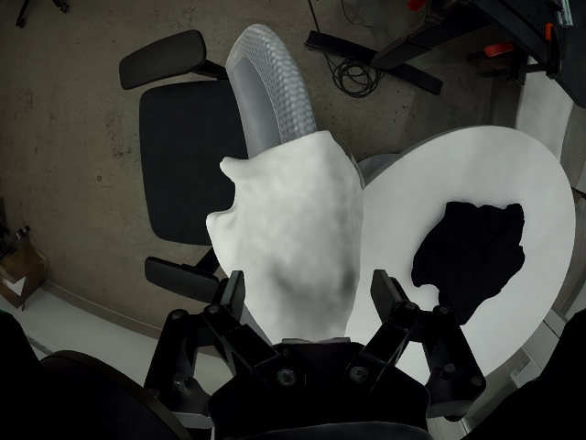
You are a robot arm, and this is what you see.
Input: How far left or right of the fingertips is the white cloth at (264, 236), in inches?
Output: Left: 1.2 inches.
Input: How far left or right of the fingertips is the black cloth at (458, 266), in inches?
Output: Right: 11.4 inches.
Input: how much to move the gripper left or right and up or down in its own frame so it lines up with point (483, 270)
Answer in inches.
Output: Right: 14.3 inches, down: 5.8 inches.
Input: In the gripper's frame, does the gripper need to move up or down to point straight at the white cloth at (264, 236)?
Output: Up.
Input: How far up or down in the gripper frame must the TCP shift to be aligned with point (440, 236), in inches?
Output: Down: 3.5 inches.
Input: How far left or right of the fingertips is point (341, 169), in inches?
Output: Right: 0.9 inches.
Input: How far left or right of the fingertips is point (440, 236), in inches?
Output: Right: 10.4 inches.
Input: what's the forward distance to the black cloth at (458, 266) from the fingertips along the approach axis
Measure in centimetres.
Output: About 19.8 centimetres.
